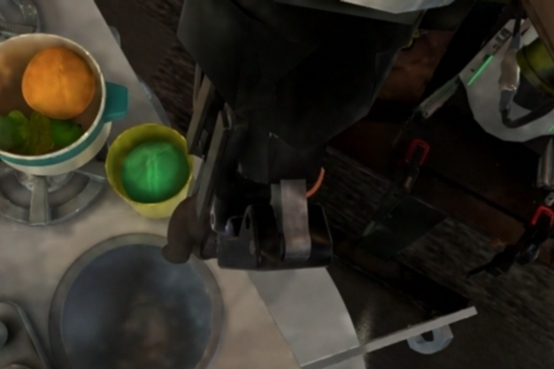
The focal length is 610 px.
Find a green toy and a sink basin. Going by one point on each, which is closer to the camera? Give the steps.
Green toy: at (60, 131), depth: about 56.4 cm
Sink basin: at (167, 326), depth: about 64.7 cm
Compare the depths: 56.4 < 64.7
Closer to the camera: green toy
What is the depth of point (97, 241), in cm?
60.2
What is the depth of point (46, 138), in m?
0.556
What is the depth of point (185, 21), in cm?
19.1
